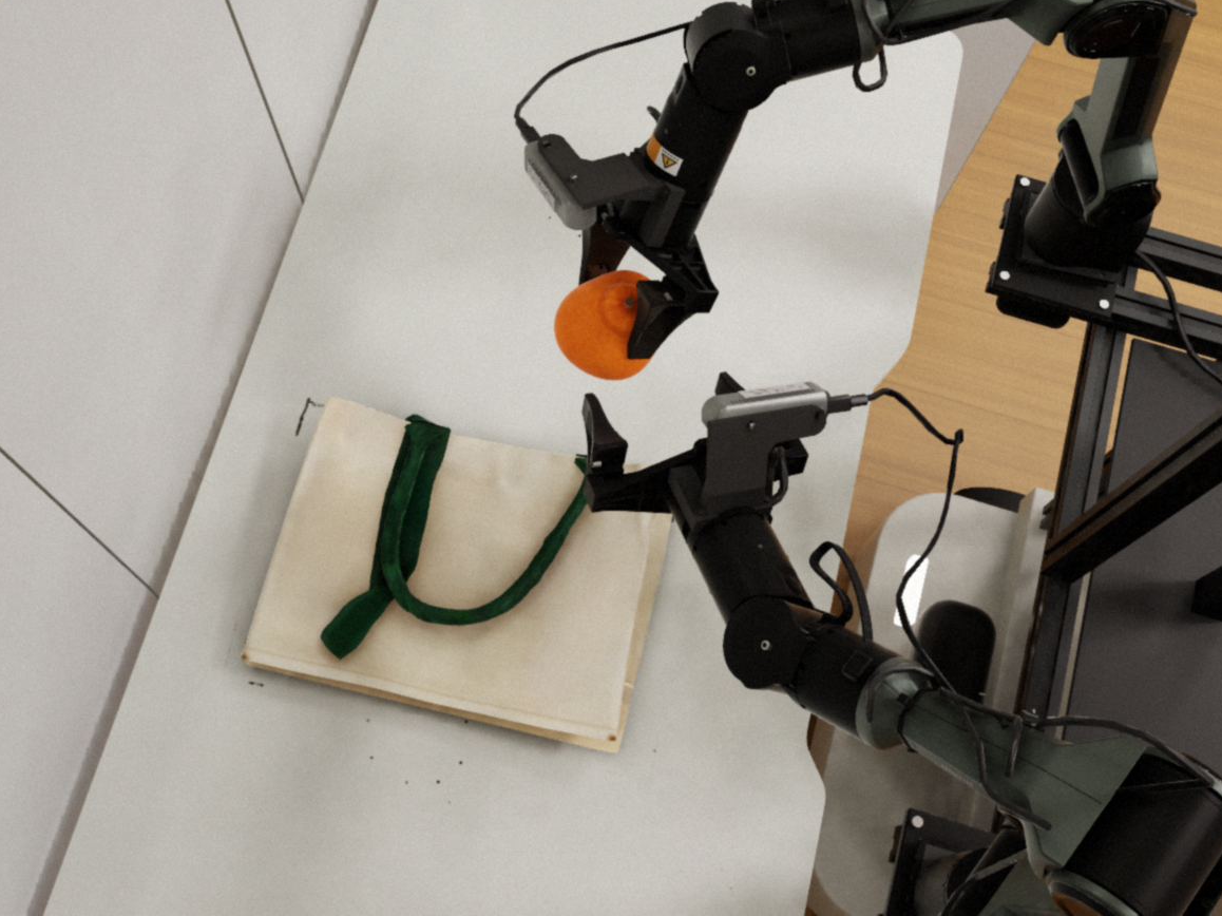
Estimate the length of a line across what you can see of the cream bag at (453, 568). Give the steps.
Actual size ≈ 32.8 cm
Opposite edges: (282, 527), (649, 616)
Apparent size = √((649 − 282)² + (616 − 527)²) = 378 px
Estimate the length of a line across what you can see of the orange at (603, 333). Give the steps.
Actual size ≈ 7.9 cm
Opposite edges: (600, 276), (606, 379)
Apparent size = √((606 − 600)² + (379 − 276)²) = 103 px
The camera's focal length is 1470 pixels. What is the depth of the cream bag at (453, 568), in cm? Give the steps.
Distance from the camera = focal length × actual size / apparent size = 1470 × 32.8 / 378 = 127.6 cm
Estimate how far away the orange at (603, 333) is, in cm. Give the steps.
Distance from the camera = focal length × actual size / apparent size = 1470 × 7.9 / 103 = 112.7 cm
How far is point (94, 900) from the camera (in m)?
1.184
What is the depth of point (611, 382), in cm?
136.7
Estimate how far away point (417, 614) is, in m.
1.238
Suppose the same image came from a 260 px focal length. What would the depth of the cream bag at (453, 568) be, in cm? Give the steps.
Distance from the camera = focal length × actual size / apparent size = 260 × 32.8 / 378 = 22.6 cm
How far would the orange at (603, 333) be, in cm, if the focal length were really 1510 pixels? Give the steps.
Distance from the camera = focal length × actual size / apparent size = 1510 × 7.9 / 103 = 115.8 cm
